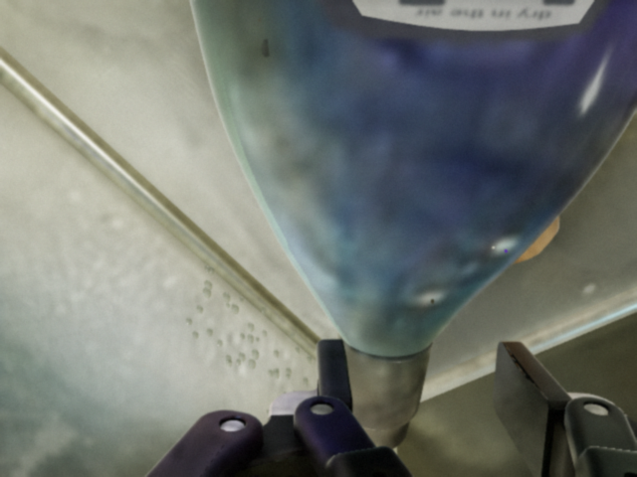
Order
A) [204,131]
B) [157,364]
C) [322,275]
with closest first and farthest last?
[322,275] → [157,364] → [204,131]

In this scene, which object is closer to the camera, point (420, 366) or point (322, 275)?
point (322, 275)

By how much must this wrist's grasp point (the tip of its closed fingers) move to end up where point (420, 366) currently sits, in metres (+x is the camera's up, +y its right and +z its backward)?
(-0.001, 0.003, -0.009)

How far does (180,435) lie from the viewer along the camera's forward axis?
17.0 cm

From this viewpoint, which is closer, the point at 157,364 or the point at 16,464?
the point at 16,464

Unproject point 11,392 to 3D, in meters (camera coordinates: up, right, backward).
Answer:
(-0.036, -0.072, -0.135)

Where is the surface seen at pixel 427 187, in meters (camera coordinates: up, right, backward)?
(0.012, 0.024, -0.128)

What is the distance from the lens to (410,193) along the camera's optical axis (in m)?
0.129

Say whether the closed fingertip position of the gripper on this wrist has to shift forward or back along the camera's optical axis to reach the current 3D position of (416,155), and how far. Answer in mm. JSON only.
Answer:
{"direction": "back", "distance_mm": 48}

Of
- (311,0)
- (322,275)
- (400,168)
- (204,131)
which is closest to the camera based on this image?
(311,0)

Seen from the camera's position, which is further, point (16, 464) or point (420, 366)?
point (420, 366)

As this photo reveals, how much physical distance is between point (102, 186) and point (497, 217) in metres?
0.131

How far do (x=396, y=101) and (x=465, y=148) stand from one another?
19mm

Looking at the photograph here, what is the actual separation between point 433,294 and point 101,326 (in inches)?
3.76

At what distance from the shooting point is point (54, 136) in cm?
18.9

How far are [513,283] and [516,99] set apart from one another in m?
0.130

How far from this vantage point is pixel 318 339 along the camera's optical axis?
0.835 ft

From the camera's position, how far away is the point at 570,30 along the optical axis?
0.361 feet

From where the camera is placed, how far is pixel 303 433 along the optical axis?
114 millimetres

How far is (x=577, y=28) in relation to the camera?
0.361 ft

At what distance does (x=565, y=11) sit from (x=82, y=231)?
0.145m

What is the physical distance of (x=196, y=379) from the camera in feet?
0.614

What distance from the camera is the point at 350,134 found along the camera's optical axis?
0.390 feet

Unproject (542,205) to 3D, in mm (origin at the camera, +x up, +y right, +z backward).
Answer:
(8, 54, -137)

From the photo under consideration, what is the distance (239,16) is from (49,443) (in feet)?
0.351

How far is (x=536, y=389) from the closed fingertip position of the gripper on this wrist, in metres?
0.041

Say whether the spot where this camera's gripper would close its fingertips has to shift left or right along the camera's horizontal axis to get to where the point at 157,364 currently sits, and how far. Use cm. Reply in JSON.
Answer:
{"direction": "left", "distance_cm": 7.9}
